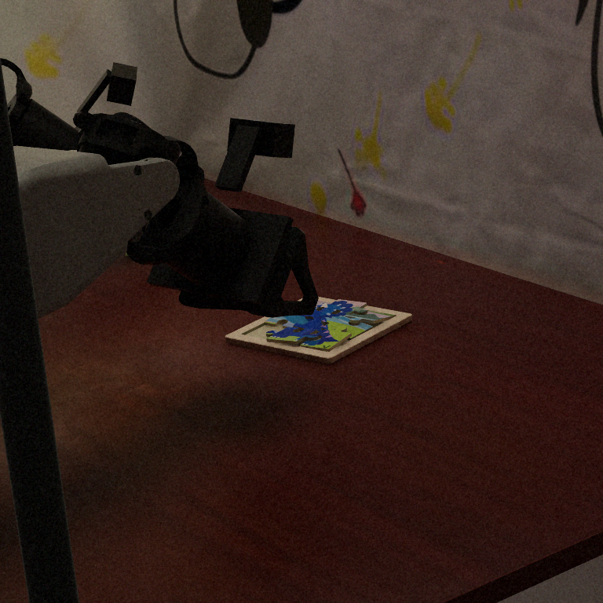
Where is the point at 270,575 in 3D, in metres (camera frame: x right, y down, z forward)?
(-0.018, 0.163, 1.138)

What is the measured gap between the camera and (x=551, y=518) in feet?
3.859

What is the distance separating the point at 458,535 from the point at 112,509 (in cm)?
23.3

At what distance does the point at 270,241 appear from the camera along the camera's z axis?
1320 mm

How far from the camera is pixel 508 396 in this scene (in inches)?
53.76

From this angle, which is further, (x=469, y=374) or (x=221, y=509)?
(x=469, y=374)

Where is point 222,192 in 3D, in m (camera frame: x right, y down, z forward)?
(-0.080, -0.110, 1.940)

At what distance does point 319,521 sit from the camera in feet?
3.943

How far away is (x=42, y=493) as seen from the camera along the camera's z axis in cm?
82.1

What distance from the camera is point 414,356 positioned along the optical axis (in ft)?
4.784

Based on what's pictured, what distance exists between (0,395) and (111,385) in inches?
25.60

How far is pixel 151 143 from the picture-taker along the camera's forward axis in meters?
1.229

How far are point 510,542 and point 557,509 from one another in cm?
5.1

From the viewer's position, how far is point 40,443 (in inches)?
32.06

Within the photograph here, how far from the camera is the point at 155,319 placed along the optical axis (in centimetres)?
159.1

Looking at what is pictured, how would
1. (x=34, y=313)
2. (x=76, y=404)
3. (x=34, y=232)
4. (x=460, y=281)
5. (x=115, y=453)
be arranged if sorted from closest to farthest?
(x=34, y=313) → (x=34, y=232) → (x=115, y=453) → (x=76, y=404) → (x=460, y=281)

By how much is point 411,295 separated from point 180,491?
39.1cm

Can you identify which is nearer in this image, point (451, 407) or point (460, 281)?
point (451, 407)

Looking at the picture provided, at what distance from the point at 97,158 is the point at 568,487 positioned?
362 millimetres

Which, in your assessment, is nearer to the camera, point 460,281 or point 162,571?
point 162,571

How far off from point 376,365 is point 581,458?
23.7 cm

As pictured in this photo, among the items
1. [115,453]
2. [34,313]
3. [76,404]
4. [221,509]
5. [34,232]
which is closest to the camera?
[34,313]

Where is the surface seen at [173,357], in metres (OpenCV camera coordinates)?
(-0.101, 0.044, 1.503)
